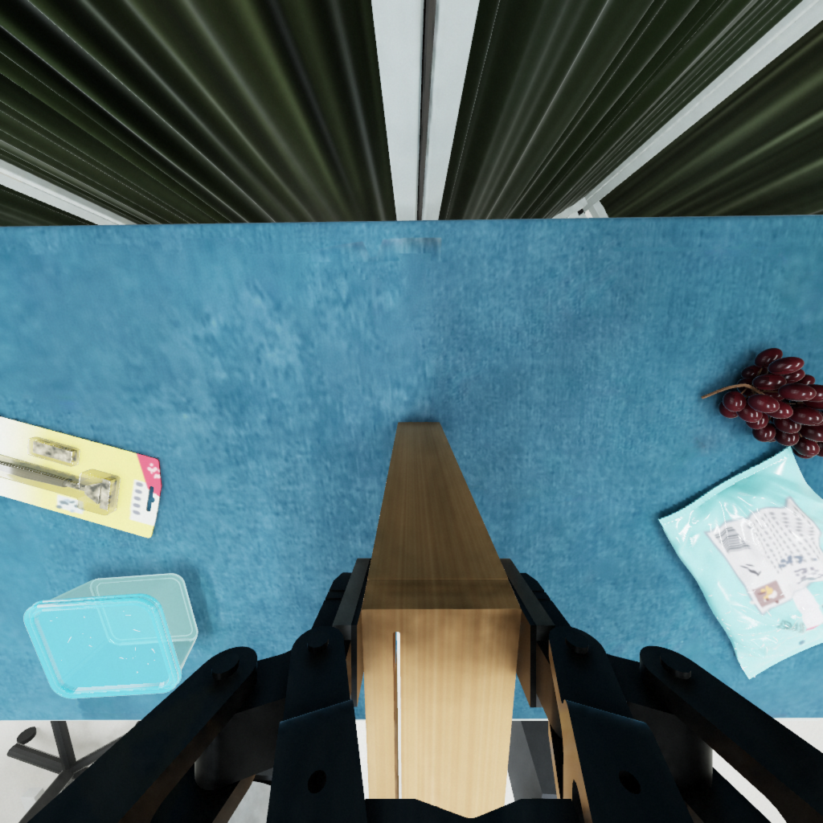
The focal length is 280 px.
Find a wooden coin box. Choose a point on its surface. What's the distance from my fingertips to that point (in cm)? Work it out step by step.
Where the fingertips would meet: pixel (433, 589), depth ≈ 10.7 cm
Wooden coin box: pixel (460, 699), depth ≈ 8.7 cm
Forward = object depth − fingertip depth = 8.7 − 10.7 = -2.0 cm
Right of the fingertips ≈ 0.6 cm
Down from the fingertips ≈ 2.1 cm
Total distance = √(forward² + right² + down²) = √((-2.0)² + 0.6² + 2.1²) = 3.0 cm
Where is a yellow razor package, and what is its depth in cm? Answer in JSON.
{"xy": [69, 485], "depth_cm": 30.9}
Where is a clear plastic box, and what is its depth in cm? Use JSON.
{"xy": [163, 589], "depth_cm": 31.8}
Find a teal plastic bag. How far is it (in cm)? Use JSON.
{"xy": [769, 535], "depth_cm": 29.8}
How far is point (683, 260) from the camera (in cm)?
27.7
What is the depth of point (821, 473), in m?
0.319
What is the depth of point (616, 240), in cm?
27.4
